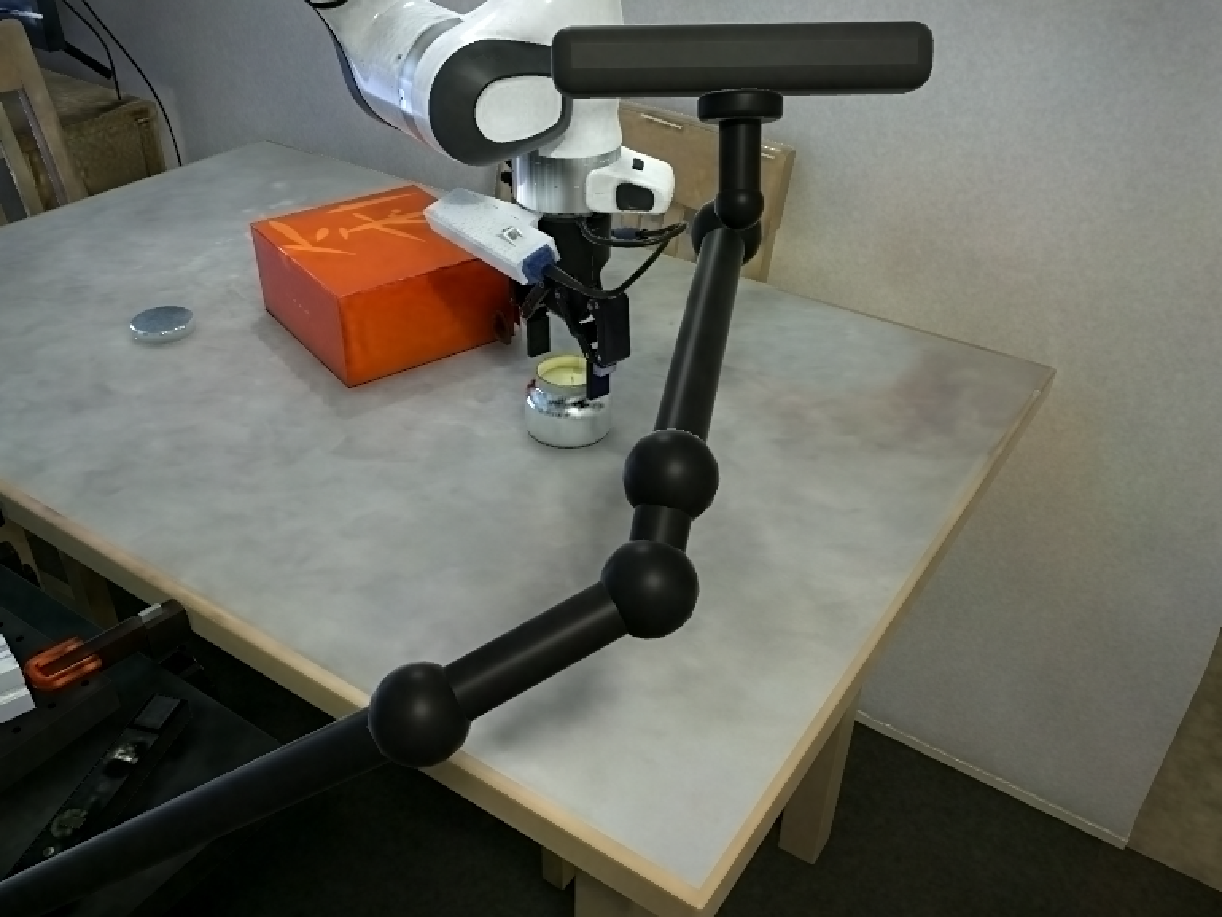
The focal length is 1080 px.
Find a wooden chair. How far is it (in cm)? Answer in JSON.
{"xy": [16, 61], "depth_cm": 168.3}
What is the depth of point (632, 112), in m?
1.380
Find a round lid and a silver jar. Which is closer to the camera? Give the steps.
Round lid: pixel (172, 330), depth ≈ 112.8 cm
Silver jar: pixel (564, 374), depth ≈ 100.5 cm
Comparison: 100.5 < 112.8
Closer to the camera: silver jar
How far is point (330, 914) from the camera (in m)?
1.422
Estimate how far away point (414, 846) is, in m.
1.510
